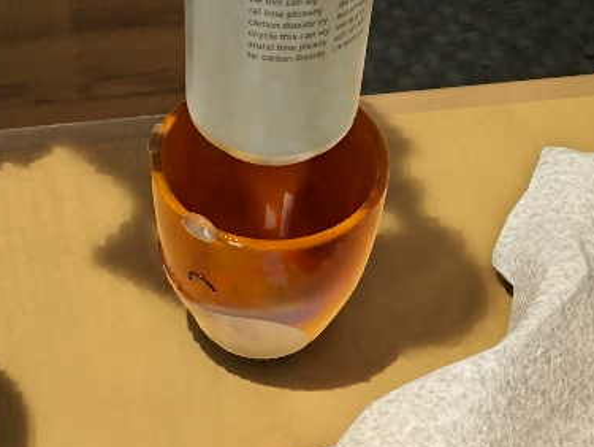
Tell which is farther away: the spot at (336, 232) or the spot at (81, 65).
The spot at (81, 65)
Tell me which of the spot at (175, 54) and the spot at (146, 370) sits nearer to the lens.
The spot at (146, 370)
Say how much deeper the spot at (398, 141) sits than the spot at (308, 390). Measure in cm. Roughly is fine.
9 cm
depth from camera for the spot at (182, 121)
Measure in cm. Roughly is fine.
41 cm
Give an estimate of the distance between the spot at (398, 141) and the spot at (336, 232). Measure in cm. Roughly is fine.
17 cm
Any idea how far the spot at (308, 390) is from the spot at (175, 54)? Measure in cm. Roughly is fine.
134 cm
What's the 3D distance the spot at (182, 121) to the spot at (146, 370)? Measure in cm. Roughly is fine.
10 cm
